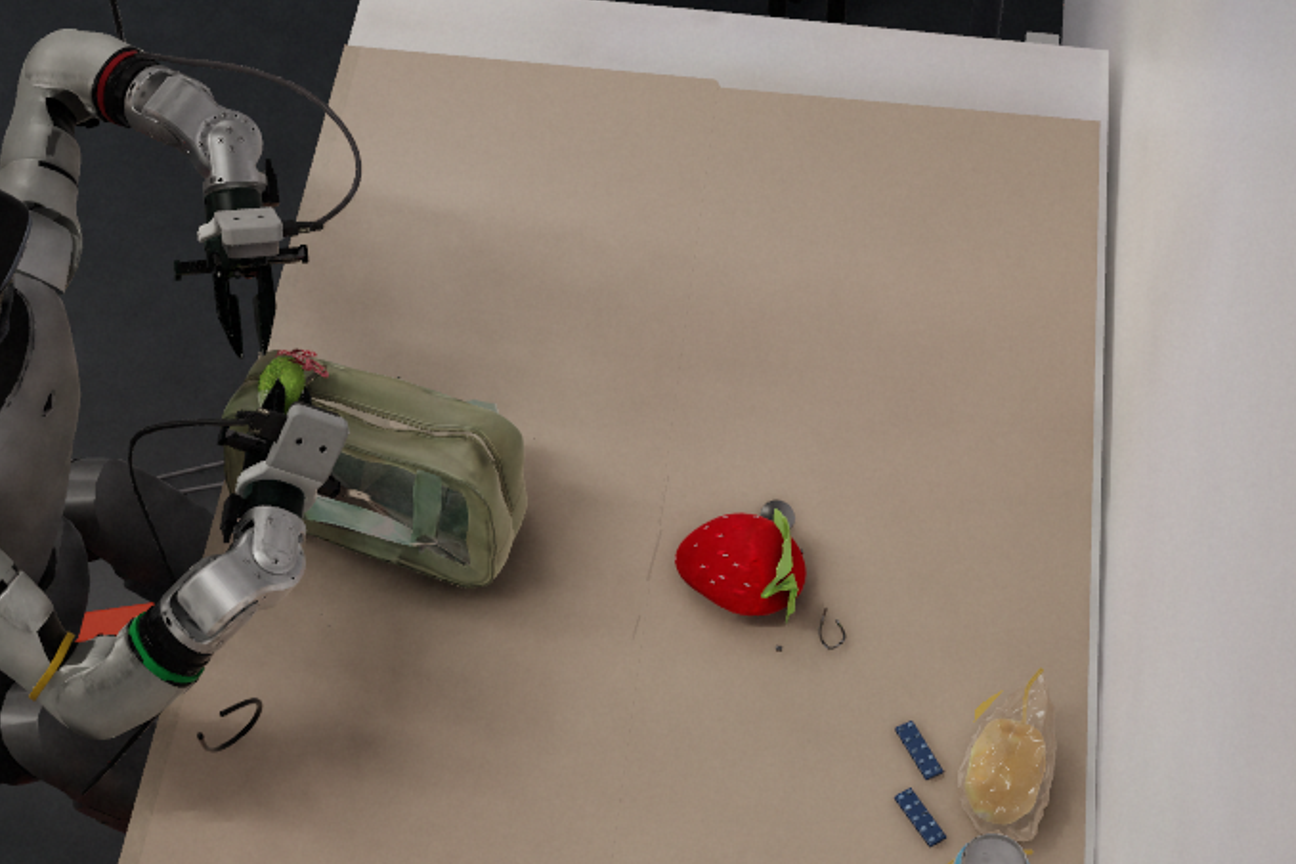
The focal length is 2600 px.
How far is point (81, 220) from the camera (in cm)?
350.4
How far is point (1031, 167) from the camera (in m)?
2.566
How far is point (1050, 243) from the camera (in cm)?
251.0
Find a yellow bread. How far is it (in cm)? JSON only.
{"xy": [1021, 727], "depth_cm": 214.4}
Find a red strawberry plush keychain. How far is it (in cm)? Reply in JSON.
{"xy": [744, 545], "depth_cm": 224.5}
